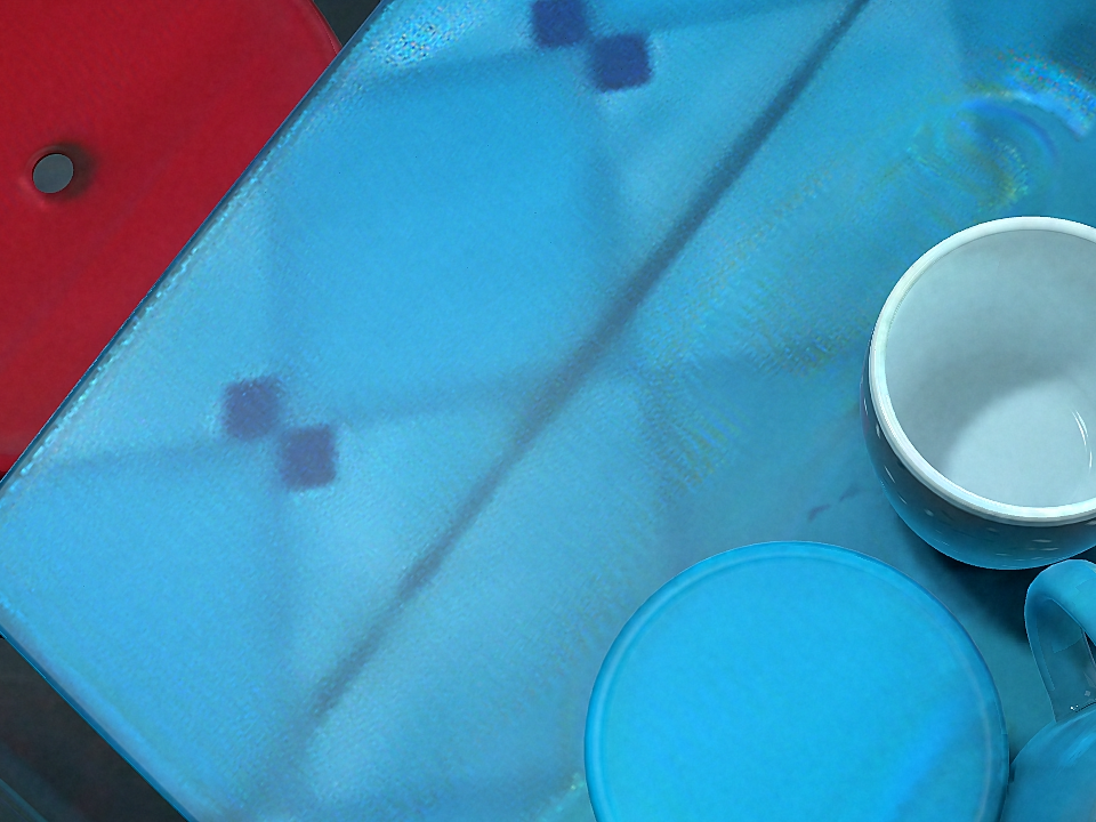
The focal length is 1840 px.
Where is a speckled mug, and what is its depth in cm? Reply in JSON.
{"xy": [1036, 453], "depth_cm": 54.4}
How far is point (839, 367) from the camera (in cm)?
56.7
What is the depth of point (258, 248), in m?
0.61
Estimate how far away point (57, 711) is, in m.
0.79
